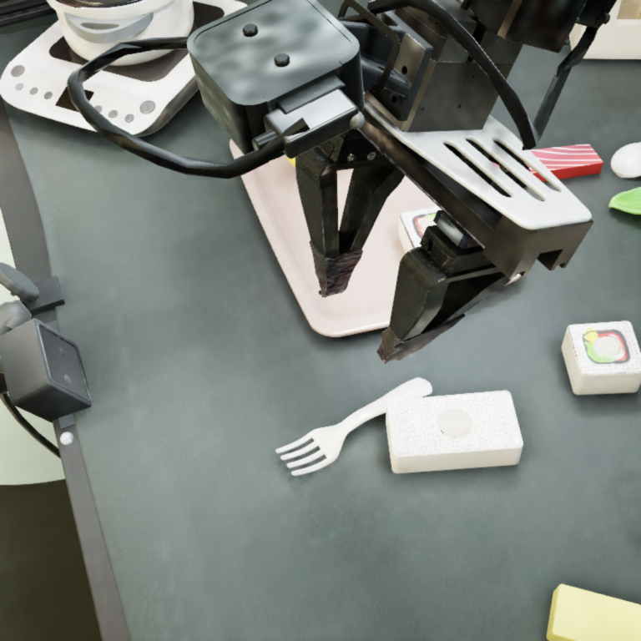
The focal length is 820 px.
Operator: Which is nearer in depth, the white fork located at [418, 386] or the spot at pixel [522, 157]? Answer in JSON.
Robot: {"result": "spot at pixel [522, 157]"}
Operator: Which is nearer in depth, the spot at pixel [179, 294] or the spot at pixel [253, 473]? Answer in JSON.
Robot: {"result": "spot at pixel [253, 473]"}
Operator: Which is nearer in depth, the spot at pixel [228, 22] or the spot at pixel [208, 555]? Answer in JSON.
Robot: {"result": "spot at pixel [228, 22]"}
